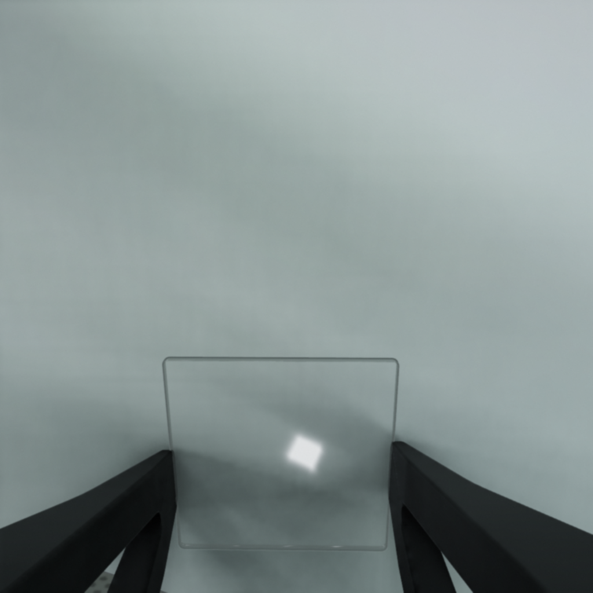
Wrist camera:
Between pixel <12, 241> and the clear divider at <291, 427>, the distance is 7.0 centimetres.
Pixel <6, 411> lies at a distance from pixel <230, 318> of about 5.6 centimetres.
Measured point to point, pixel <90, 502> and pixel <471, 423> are 8.1 centimetres apart.
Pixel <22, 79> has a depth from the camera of 9.7 centimetres.
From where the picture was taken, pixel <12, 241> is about 10.6 centimetres away.
